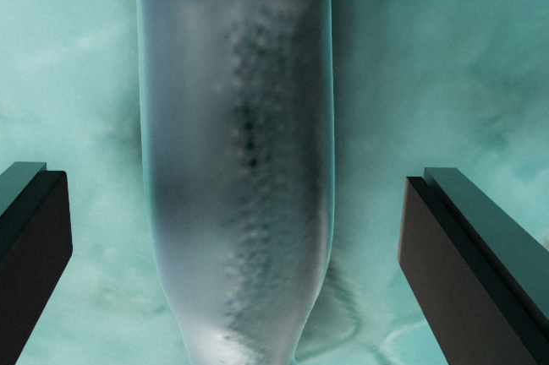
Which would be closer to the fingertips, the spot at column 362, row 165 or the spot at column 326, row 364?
the spot at column 362, row 165
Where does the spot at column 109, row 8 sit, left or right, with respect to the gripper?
left
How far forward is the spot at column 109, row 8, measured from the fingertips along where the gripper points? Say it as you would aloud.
seven millimetres
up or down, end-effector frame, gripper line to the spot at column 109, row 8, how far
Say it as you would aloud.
twenty-six millimetres up
